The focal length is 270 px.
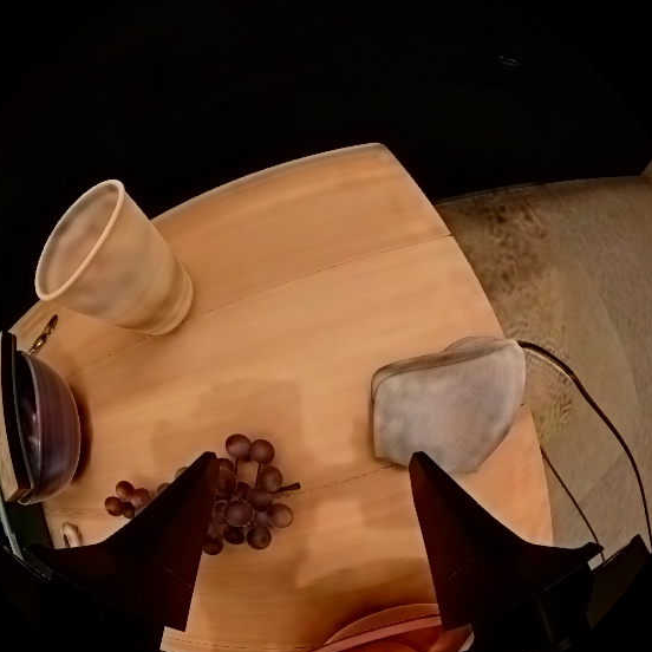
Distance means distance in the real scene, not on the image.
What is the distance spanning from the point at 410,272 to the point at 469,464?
0.469 feet

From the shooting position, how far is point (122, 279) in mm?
121

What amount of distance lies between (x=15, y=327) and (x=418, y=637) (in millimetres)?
650

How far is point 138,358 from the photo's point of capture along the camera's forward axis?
0.195 metres

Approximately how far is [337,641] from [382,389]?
158mm

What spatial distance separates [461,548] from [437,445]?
8.8 centimetres

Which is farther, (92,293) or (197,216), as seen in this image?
(197,216)

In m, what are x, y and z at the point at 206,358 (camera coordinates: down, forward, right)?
(0.024, 0.190, -0.090)

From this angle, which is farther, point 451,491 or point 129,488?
point 129,488

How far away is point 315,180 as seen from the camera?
0.789ft

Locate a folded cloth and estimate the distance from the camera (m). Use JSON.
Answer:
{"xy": [411, 396], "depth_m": 0.155}

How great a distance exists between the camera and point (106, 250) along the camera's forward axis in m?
0.104

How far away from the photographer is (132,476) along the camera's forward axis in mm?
162

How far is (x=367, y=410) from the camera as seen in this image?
170 mm

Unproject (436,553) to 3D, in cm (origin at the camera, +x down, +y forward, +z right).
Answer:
(7.7, 6.5, 4.0)

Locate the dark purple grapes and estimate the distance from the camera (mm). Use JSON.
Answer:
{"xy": [272, 480], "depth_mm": 140}

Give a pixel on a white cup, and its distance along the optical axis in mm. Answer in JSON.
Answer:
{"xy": [113, 274], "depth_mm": 115}

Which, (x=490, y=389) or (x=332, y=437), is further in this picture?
(x=332, y=437)

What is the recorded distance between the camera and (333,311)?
19.4 cm

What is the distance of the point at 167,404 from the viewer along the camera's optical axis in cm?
18.1
